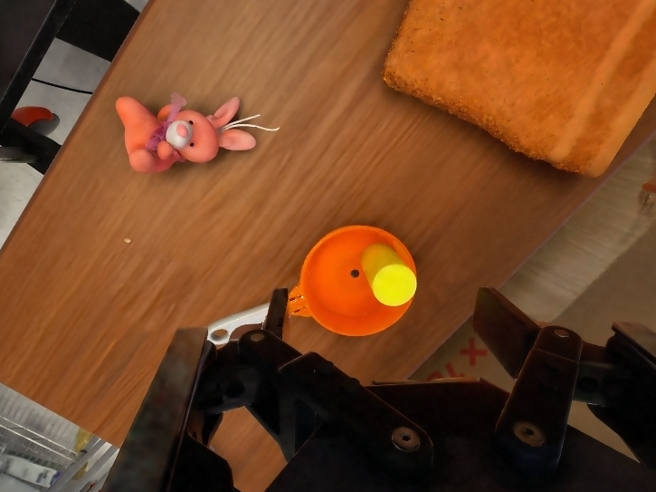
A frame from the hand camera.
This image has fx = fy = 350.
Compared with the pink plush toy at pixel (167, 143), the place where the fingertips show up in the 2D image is lower.
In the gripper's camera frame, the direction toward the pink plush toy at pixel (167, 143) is up.
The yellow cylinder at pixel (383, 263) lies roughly 64 mm from the fingertips.
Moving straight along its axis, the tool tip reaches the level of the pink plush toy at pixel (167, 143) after 85 mm.
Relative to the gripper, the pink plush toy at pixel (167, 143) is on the left.
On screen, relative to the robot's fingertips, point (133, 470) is lower.
